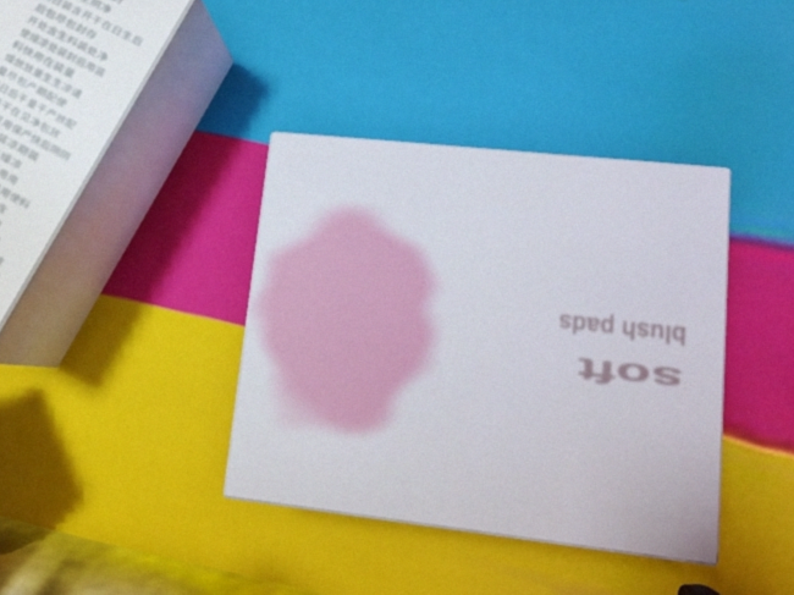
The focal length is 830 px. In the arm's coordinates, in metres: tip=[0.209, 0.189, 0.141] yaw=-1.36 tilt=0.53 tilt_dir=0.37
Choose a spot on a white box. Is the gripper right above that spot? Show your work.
White box: pixel (353, 398)
Going straight down, the gripper lands at: (350, 512)
Offset right in the image: about 0.002 m
Offset up in the image: about 0.025 m
Image right, in the arm's axes = (cos(yaw), sin(yaw)) = (cos(-1.36), sin(-1.36)) = (0.209, -0.978)
Image up, in the arm's axes = (-sin(yaw), cos(yaw)) = (0.978, 0.209)
Move = offset right * image right + offset up * image up = 0.002 * (0.209, -0.978) + 0.025 * (0.978, 0.209) = (0.025, 0.003) m
Goal = tip + move = (0.209, 0.189) + (0.025, 0.003) = (0.234, 0.192) m
Length of the move = sqrt(0.025^2 + 0.003^2) = 0.025 m
Lined up (within 0.02 m)? 0.025 >= 0.02, so no
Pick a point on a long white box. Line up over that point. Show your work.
Long white box: pixel (40, 71)
Going straight down, the gripper lands at: (350, 512)
Offset right in the image: about -0.062 m
Offset up in the image: about 0.087 m
Image right, in the arm's axes = (cos(yaw), sin(yaw)) = (cos(-1.36), sin(-1.36)) = (0.209, -0.978)
Image up, in the arm's axes = (-sin(yaw), cos(yaw)) = (0.978, 0.209)
Move = offset right * image right + offset up * image up = -0.062 * (0.209, -0.978) + 0.087 * (0.978, 0.209) = (0.072, 0.079) m
Goal = tip + move = (0.209, 0.189) + (0.072, 0.079) = (0.281, 0.268) m
Length of the move = sqrt(0.072^2 + 0.079^2) = 0.107 m
Lined up before moving (within 0.02 m)? 0.107 >= 0.02, so no
